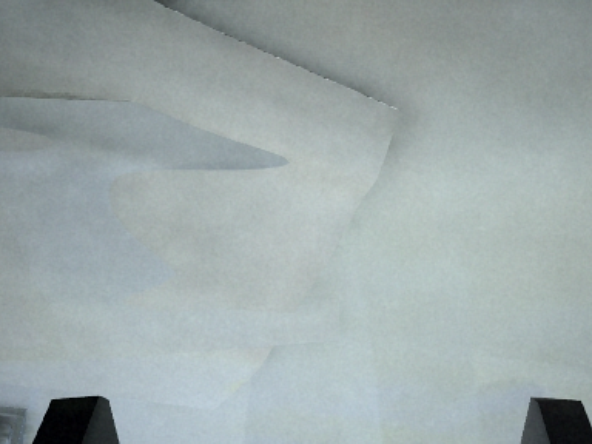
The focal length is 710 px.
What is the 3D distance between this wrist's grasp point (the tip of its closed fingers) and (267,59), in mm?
54

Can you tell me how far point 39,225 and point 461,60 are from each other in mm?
90

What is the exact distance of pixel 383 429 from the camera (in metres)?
0.262

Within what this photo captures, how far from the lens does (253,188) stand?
0.457ft

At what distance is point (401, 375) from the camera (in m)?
0.220

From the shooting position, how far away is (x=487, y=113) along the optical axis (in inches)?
4.84

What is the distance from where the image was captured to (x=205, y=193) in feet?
0.463

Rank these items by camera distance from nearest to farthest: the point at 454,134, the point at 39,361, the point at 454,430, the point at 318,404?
the point at 454,134, the point at 39,361, the point at 318,404, the point at 454,430

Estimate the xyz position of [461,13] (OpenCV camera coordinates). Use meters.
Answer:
(0.025, -0.031, 0.105)

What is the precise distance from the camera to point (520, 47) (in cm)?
11.0

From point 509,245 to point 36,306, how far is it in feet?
0.376

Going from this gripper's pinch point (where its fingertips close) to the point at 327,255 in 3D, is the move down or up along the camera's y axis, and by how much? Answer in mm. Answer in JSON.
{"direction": "up", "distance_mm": 21}

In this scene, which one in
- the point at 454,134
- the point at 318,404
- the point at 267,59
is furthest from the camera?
the point at 318,404

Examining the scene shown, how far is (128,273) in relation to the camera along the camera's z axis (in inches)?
6.50

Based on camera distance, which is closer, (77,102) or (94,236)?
(77,102)

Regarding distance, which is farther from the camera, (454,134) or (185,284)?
(185,284)

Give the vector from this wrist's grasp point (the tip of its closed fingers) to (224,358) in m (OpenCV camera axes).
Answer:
(-0.023, 0.010, 0.096)

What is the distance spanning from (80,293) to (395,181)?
8.2 cm

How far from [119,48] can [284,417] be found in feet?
0.573

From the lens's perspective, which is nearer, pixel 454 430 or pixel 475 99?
pixel 475 99

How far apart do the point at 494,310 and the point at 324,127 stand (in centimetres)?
8.8

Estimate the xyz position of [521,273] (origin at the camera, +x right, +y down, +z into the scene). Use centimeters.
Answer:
(5.4, 1.2, 16.7)

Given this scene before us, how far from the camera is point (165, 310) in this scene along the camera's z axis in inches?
7.14

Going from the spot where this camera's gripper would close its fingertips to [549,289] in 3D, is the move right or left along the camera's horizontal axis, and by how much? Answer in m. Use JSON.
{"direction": "right", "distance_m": 0.060}

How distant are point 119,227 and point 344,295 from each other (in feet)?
0.192

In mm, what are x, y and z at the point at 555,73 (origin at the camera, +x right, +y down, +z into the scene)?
(42, -24, 115)

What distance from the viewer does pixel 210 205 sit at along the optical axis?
0.144 meters
